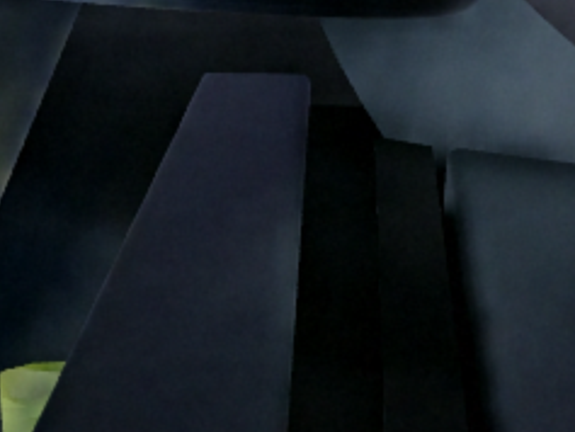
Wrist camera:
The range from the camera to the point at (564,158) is 6 centimetres.
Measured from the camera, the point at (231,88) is 7 centimetres away.
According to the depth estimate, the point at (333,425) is 4 centimetres from the camera.
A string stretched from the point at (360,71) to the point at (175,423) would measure 2 centimetres.
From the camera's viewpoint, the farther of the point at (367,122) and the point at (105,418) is the point at (367,122).
